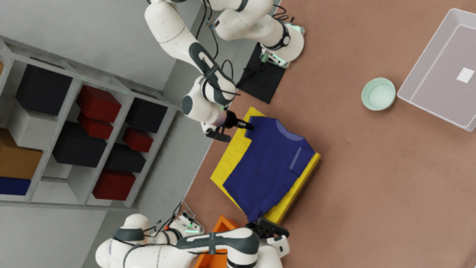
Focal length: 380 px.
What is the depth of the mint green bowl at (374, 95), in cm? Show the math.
Real size ~ 11.8 cm
Edge pixels: (362, 99), (394, 89)
Size in the image = sqrt((394 - 362)**2 + (99 - 89)**2) = 34 px
Depth = focal length * real size / size in the image = 380 * 11.8 / 34 = 131.9 cm
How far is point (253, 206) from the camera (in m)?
1.57
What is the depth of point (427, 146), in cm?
126.0
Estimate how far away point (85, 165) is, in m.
2.89
